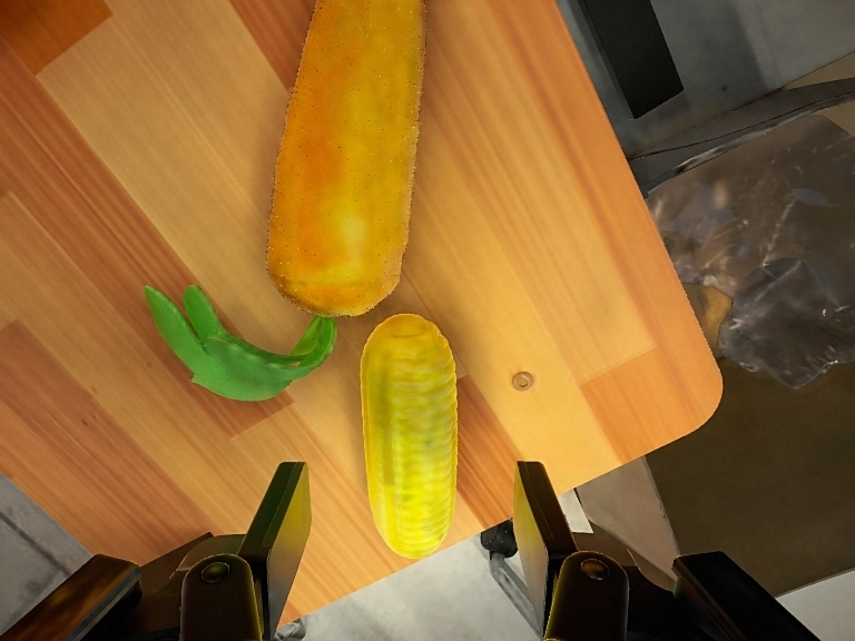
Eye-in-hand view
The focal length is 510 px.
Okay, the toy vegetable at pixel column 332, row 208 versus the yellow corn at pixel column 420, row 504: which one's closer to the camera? toy vegetable
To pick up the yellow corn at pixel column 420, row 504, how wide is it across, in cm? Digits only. 3.0
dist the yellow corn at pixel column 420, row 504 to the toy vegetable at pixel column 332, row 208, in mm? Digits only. 97
